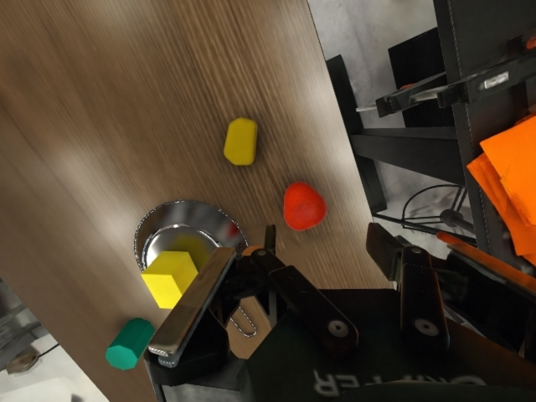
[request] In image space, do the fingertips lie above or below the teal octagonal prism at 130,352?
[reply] above
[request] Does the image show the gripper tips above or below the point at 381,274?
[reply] above
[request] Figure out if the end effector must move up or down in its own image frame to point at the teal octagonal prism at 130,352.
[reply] down
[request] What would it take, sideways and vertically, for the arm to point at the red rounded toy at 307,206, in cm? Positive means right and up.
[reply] (-0.4, 0.7)
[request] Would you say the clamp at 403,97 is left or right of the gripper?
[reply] right
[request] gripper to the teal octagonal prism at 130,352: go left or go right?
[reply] left
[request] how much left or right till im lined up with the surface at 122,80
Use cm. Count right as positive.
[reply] -17.8
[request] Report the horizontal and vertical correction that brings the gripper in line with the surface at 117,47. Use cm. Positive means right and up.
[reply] (-17.7, 14.3)
